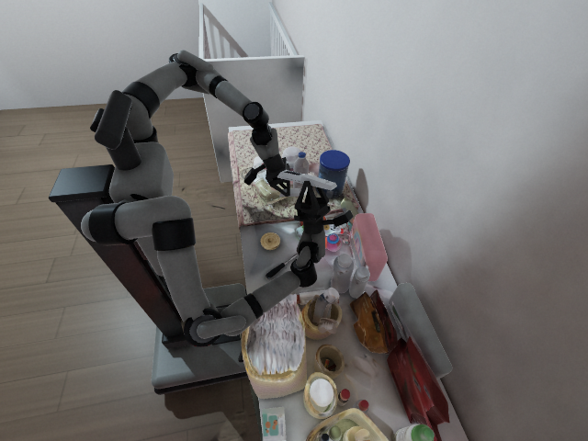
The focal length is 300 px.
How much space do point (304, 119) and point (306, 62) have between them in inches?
15.03

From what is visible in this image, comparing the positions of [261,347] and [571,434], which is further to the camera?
[261,347]

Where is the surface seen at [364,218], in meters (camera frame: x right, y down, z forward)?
(0.246, -0.008, 1.056)

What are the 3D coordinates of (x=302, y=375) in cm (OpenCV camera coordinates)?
(2.3, 41.0, 79.9)

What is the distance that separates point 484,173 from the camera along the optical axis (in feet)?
2.075

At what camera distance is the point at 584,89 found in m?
0.435

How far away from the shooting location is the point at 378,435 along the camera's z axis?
2.362ft

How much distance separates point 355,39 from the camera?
1174 millimetres

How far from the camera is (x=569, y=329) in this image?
50.0cm

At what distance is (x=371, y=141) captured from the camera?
1.144 metres

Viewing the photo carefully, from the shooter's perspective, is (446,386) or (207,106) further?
(207,106)

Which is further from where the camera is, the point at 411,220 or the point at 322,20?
the point at 322,20

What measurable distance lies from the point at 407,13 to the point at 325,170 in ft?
1.842

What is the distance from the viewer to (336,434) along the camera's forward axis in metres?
0.701

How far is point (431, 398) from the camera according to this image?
27.97 inches

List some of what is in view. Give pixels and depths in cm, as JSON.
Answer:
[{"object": "red snack bag", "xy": [412, 375], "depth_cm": 76.9}, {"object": "small oval basket", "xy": [325, 414], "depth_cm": 72.4}, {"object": "orange snack bag", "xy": [368, 335], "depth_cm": 88.2}, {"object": "brown-orange pack", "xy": [390, 333], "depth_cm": 85.9}, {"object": "white remote control", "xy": [284, 175], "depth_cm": 81.1}]

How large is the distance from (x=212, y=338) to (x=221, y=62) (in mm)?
1701

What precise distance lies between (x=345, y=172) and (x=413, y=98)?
0.427 m
